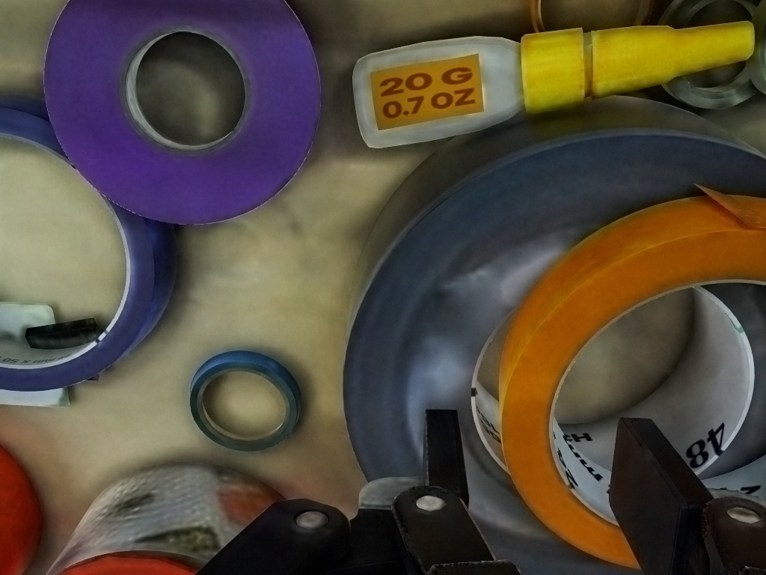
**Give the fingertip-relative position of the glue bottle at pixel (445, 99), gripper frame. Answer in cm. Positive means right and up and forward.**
[-1.6, +7.4, +6.4]

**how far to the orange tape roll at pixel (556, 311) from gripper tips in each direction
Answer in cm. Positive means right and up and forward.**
[+0.9, +2.5, +2.3]

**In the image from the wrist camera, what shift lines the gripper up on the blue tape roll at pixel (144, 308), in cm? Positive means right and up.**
[-10.9, +1.0]

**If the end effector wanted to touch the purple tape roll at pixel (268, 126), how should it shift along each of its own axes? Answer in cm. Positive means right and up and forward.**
[-6.5, +6.6, +6.2]

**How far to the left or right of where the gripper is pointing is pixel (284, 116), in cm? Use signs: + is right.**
-6.0

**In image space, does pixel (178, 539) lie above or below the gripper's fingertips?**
below

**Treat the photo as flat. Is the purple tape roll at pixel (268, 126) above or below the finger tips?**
above

